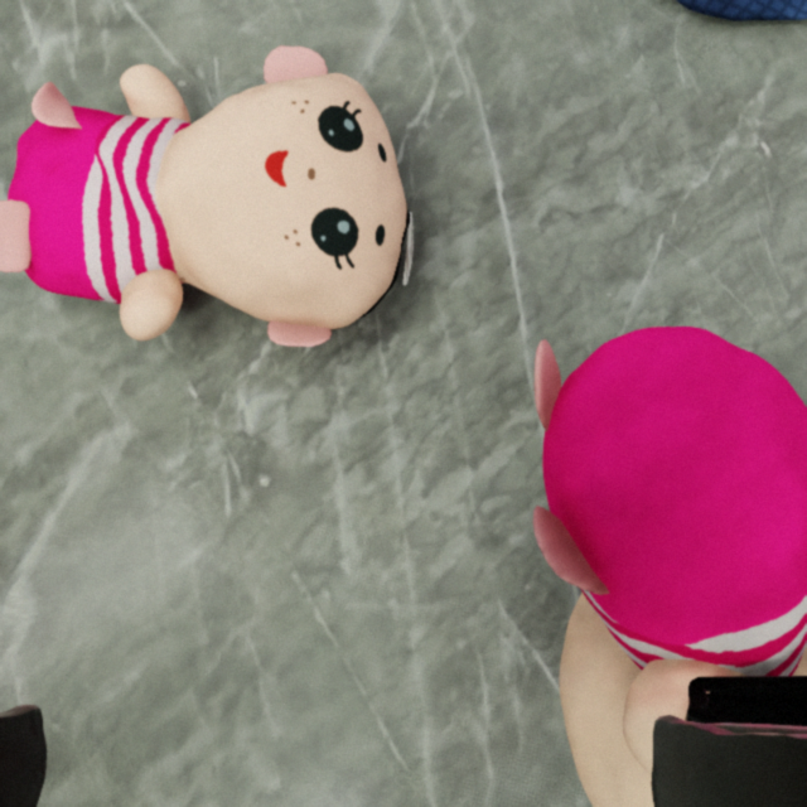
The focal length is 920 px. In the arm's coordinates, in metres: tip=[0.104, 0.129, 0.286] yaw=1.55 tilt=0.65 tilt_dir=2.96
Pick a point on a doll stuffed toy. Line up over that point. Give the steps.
Doll stuffed toy: at (334, 221)
Where the gripper would land: (304, 633)
Offset right in the picture ≈ 0.007 m
Offset up in the picture ≈ 0.169 m
Picture right, in the arm's axes = (cos(yaw), sin(yaw)) = (cos(1.55), sin(1.55)) = (0.021, 1.000)
Picture up, in the arm's axes = (-sin(yaw), cos(yaw)) = (-1.000, 0.021)
Move = offset right × picture right + offset up × picture up = 0.007 × (0.021, 1.000) + 0.169 × (-1.000, 0.021) = (-0.169, 0.011) m
Goal = tip + move = (0.104, 0.129) + (-0.169, 0.011) = (-0.065, 0.140) m
Length of the move = √((-0.169)² + 0.011²) = 0.169 m
Lined up to begin with (within 0.02 m)? 0.169 ≥ 0.02, so no
